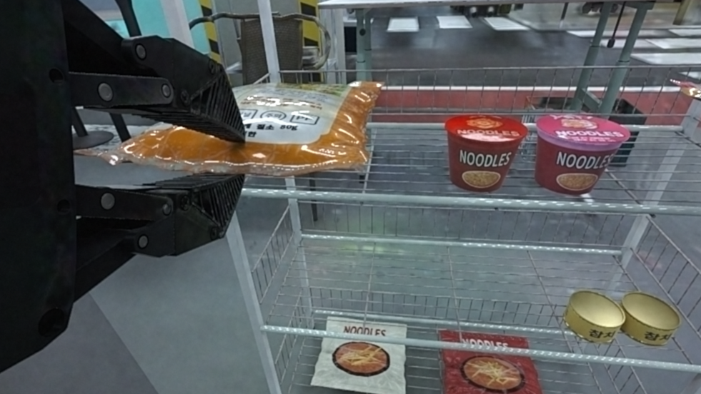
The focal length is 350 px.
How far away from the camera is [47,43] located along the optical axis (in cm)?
6.5

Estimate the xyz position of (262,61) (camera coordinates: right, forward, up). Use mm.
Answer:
(-394, 1568, 606)

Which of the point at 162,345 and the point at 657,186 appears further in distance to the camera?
the point at 162,345

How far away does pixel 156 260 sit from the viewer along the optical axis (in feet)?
4.039

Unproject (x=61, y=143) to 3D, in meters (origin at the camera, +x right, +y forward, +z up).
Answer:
(-0.056, 0.068, 0.010)

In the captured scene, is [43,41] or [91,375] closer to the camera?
[43,41]

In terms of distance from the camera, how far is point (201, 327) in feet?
3.222

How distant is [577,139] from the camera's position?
1.234 feet

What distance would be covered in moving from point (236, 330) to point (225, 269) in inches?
10.60

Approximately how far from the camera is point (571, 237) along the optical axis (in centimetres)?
126.9

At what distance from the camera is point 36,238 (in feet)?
0.210

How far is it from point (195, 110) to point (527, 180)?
68.05 inches

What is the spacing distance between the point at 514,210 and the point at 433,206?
2.575 ft

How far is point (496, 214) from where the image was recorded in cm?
140.4

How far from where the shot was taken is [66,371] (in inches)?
34.68

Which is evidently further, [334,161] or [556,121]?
[556,121]

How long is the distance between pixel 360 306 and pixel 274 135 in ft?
2.963
